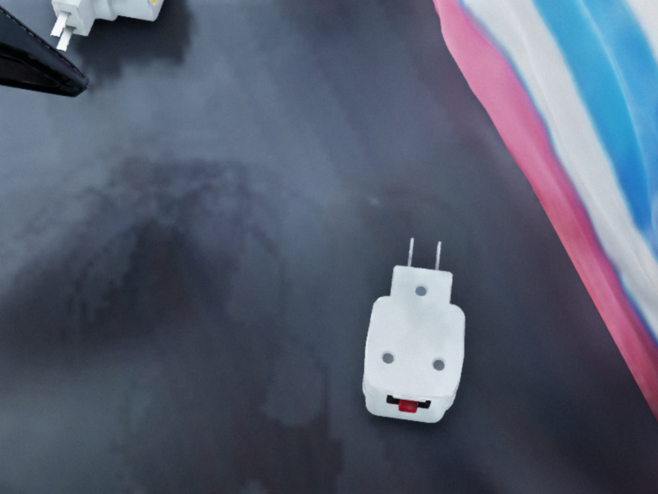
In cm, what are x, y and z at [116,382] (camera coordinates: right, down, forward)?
(-10.3, 6.6, 46.2)

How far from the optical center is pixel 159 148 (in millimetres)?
517

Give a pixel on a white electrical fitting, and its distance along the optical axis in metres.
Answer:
(409, 370), 0.413 metres

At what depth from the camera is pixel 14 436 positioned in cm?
45.1

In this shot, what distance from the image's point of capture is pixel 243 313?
1.564 feet

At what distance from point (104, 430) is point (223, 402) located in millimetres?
57

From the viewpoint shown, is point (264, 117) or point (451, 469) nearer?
point (451, 469)

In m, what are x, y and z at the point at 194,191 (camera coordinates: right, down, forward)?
(-0.071, -0.029, 0.506)

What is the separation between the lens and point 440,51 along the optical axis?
0.543 meters

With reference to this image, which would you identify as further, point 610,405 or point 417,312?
point 610,405

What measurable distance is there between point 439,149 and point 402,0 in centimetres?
10.2

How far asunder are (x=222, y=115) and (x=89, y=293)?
123 mm

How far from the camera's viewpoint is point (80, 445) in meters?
0.449

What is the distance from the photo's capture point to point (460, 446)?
448 millimetres

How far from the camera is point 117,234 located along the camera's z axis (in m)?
0.496

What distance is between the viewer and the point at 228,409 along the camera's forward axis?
45.6 cm

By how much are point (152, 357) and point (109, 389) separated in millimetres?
26

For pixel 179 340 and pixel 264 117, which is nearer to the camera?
pixel 179 340
